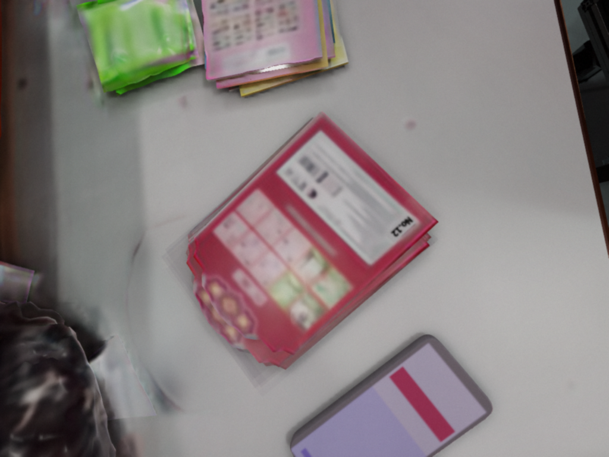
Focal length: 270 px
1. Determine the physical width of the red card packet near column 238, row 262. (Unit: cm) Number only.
19.5
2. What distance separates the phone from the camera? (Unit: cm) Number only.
21.4
